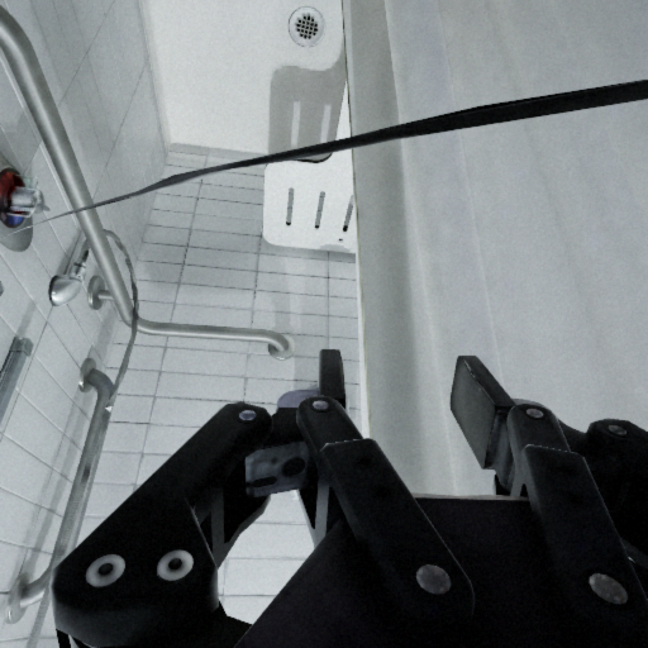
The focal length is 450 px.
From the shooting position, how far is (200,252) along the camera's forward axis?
57.57 inches

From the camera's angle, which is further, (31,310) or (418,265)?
(31,310)

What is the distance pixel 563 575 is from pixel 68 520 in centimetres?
100.3

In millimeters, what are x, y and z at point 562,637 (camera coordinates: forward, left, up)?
(65, -34, -44)

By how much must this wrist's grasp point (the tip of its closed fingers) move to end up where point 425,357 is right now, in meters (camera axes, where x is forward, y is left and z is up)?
(0.169, -0.049, -0.006)

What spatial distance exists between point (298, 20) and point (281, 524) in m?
1.414

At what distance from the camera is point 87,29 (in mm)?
954

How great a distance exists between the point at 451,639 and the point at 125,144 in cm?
140.3

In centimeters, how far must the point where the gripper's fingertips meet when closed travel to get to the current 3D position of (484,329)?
11.7

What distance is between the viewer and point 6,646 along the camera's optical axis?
824mm

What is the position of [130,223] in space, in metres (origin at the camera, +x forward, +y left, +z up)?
(1.327, 0.563, 0.294)

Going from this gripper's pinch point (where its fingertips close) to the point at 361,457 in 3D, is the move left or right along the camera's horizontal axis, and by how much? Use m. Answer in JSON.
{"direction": "left", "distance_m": 0.018}

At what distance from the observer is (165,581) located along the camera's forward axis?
0.067 meters

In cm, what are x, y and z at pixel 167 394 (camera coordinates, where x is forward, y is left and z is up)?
(120.2, 41.3, -18.6)

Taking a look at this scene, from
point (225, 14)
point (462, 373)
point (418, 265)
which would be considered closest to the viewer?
point (462, 373)

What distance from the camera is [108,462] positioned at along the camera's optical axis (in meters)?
1.093

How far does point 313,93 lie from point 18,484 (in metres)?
1.403

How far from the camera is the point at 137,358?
1.242 metres

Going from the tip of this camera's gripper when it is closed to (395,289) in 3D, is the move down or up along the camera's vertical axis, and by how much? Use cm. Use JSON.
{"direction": "up", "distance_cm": 5.1}

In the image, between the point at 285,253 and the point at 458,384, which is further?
the point at 285,253

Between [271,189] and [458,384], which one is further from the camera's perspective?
[271,189]

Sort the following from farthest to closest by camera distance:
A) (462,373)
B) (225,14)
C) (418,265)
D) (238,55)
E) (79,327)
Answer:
(238,55)
(225,14)
(79,327)
(418,265)
(462,373)

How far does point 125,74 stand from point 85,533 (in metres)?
1.135

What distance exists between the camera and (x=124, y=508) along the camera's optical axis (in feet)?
0.263

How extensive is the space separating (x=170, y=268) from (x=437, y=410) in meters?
1.260

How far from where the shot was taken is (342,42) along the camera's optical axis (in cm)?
141.7

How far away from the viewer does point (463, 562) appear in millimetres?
76
